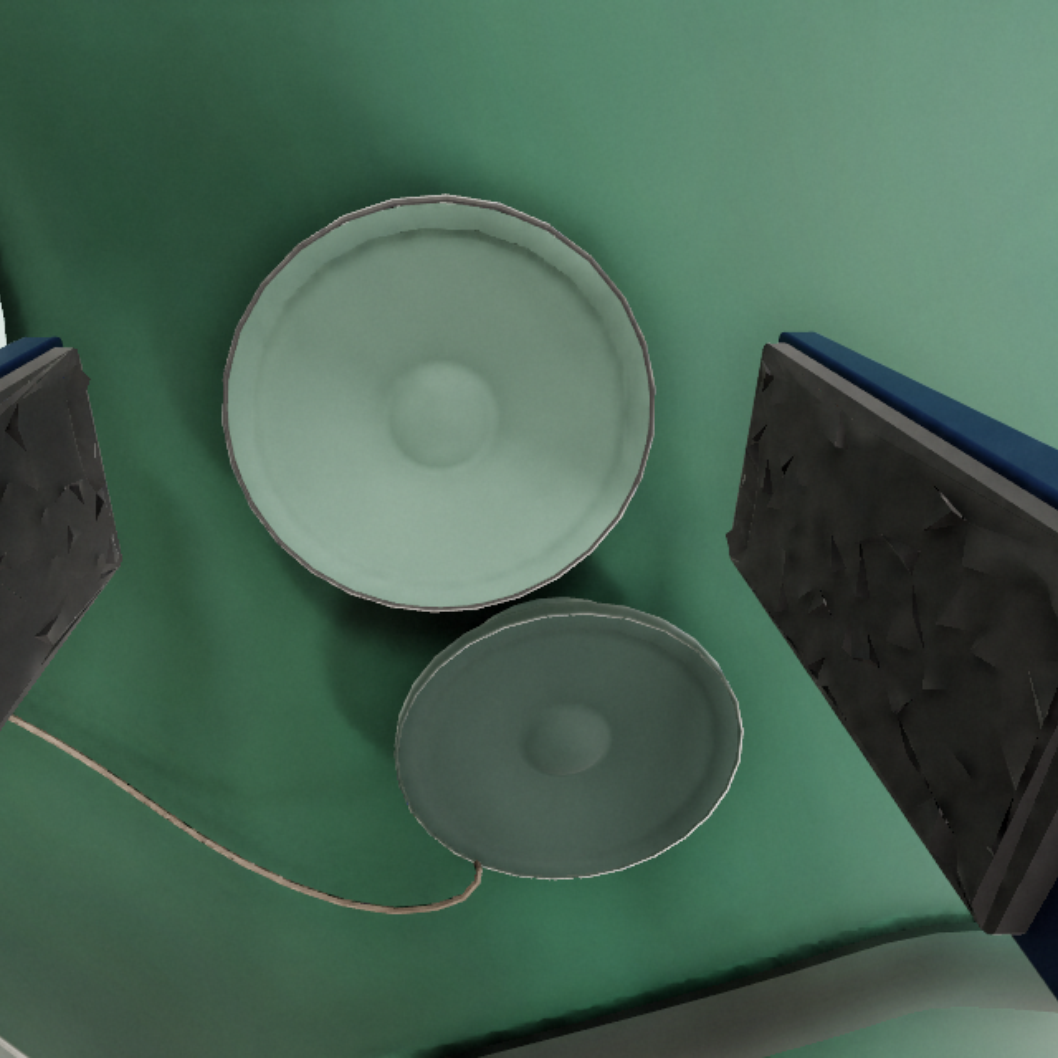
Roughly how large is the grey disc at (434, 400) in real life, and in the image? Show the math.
Real size: about 5.1 cm
Opposite edges: (277, 266), (599, 541)
Size in the image = sqrt((599 - 277)^2 + (541 - 266)^2) = 423 px
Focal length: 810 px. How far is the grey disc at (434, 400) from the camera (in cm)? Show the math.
Depth = focal length * real size / size in the image = 810 * 5.1 / 423 = 9.8 cm
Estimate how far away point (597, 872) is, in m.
0.130
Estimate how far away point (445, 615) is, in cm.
13.2
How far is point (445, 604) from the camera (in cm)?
10.7
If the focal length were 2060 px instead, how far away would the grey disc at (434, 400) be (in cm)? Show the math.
Depth = focal length * real size / size in the image = 2060 * 5.1 / 423 = 24.8 cm
